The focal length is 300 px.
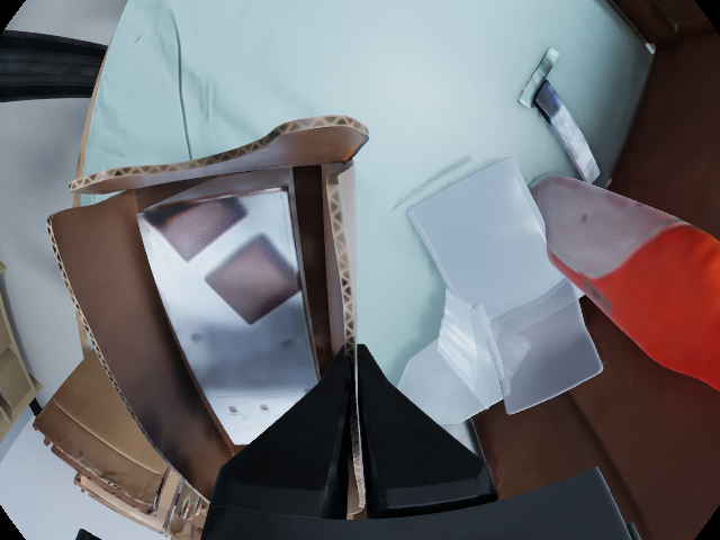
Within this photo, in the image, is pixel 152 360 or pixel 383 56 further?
pixel 383 56

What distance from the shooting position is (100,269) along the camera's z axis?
0.084 metres

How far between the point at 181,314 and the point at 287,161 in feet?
0.292

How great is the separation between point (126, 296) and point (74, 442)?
379mm

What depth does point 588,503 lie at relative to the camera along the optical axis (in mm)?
27

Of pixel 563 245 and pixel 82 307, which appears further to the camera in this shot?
pixel 563 245

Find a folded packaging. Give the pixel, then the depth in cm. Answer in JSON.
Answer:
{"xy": [457, 343], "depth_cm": 27.5}

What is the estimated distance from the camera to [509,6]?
18.1cm

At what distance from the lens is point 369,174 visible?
0.259 meters

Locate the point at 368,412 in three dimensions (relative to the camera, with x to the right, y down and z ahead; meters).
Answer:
(0.002, 0.032, 0.061)

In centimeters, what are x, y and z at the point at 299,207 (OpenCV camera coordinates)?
(-5.3, -5.5, 25.5)

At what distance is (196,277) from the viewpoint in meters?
0.120

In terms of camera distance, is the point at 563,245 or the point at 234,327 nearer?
the point at 234,327

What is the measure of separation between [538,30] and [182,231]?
1.144ft

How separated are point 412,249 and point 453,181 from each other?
78 millimetres

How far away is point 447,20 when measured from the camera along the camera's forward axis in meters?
0.195

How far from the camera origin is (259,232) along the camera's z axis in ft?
0.391

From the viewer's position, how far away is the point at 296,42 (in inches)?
8.05
